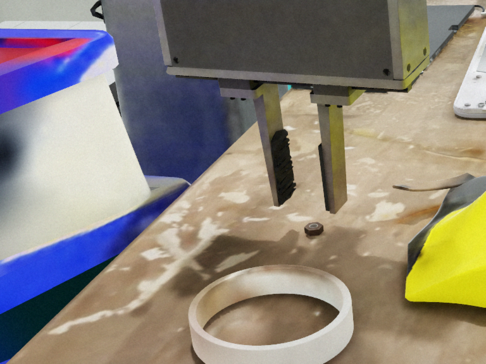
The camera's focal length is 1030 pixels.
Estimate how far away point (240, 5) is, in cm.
61.5
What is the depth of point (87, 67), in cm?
74.6
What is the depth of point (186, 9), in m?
0.64
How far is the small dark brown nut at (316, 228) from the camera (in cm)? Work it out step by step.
Physical size: about 1.3 cm
Edge pixels: (304, 230), (323, 228)
Size in pixels = sqrt((323 - 304)^2 + (230 - 228)^2) = 19 px
Depth = focal length * physical size / size in pixels = 1030 * 1.3 / 19 = 70.5 cm
